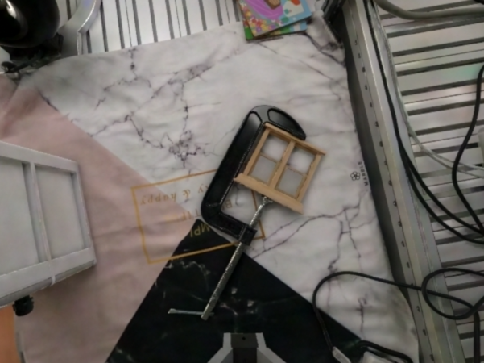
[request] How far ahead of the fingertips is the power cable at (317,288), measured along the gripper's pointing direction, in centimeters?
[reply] 25.9 cm
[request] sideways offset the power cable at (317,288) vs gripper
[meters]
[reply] Right: 0.175 m
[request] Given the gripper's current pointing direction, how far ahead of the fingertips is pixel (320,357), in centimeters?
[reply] 25.7 cm
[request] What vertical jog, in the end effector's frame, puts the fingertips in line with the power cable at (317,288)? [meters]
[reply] Down: 0.071 m
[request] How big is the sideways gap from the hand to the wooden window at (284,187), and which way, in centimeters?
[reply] Right: 10.9 cm
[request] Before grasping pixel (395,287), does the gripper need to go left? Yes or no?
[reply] No
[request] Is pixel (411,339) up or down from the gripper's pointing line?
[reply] Down
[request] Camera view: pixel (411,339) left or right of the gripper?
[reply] Right
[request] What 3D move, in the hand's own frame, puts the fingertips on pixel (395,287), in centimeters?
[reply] Right: 33.1 cm, then down: 6.5 cm, then forward: 25.0 cm
